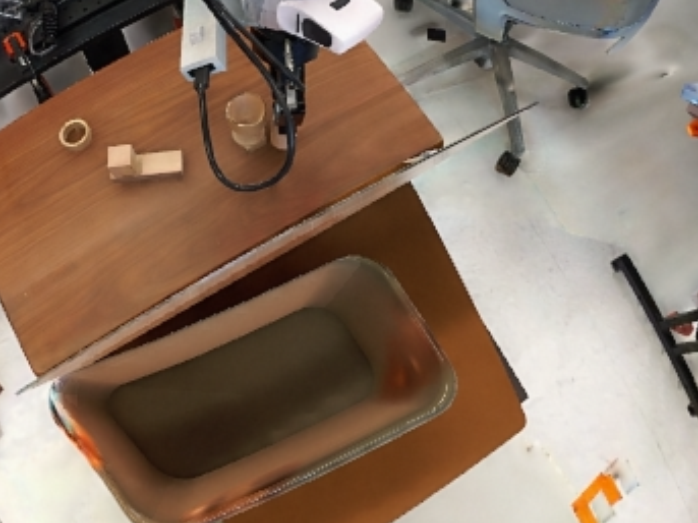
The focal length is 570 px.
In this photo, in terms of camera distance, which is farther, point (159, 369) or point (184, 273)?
point (159, 369)

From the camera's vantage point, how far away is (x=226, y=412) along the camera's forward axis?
2.405 feet

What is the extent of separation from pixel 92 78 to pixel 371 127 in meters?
0.386

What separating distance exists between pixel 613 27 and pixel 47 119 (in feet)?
3.661

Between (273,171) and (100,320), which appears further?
(273,171)

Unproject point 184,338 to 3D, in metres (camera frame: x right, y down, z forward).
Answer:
(-0.191, 0.089, 0.632)

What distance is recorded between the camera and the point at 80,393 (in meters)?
0.635

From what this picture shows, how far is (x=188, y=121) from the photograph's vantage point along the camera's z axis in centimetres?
69.6

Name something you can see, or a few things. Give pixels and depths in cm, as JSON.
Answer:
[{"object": "tub", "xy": [243, 432], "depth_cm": 72.9}]

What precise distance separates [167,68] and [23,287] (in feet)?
1.143

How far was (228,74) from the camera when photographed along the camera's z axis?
2.370 ft

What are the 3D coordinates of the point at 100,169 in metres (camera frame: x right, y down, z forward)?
(-0.310, -0.122, 0.663)

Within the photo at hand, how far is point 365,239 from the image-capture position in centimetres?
83.1

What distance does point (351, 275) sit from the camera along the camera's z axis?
2.232 feet

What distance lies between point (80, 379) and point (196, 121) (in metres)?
0.356

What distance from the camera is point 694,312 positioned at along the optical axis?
1307 mm

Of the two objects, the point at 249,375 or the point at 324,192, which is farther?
the point at 249,375

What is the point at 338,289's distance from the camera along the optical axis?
73.0 cm
